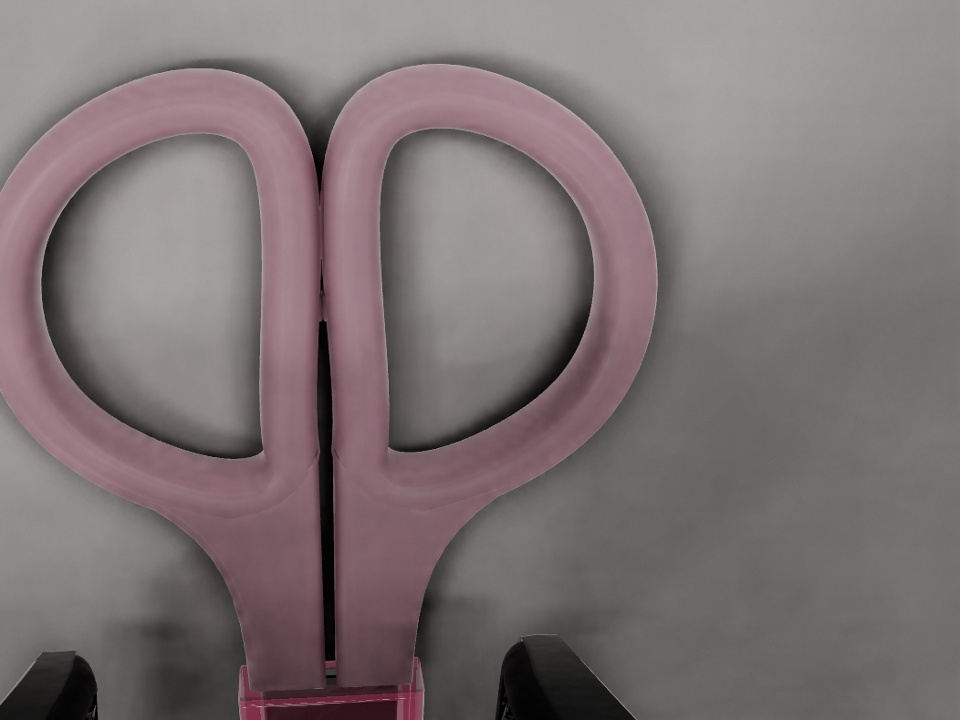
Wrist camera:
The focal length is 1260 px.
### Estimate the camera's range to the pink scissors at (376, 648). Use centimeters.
approx. 11.5 cm

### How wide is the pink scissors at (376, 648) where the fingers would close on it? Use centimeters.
approx. 5.0 cm

